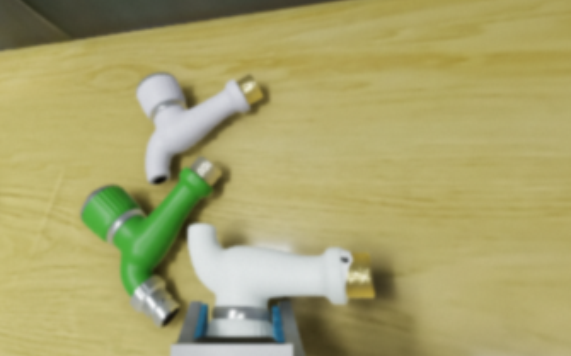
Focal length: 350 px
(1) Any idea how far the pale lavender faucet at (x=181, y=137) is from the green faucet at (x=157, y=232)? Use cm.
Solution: Estimated: 7.0 centimeters.
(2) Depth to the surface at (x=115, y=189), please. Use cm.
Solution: 23.3 centimeters.
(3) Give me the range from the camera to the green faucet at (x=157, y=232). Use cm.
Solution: I'd estimate 22.0 centimeters.
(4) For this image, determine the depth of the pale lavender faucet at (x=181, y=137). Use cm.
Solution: About 24.5 centimeters from the camera.
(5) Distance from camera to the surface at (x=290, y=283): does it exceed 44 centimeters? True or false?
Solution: false
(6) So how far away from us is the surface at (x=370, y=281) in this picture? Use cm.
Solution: That's 16.9 centimeters.
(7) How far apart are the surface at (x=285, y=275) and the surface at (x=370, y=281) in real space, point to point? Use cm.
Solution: Just about 3.9 centimeters.
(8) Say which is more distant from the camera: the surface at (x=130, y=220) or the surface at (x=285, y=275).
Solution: The surface at (x=130, y=220) is the farther one.
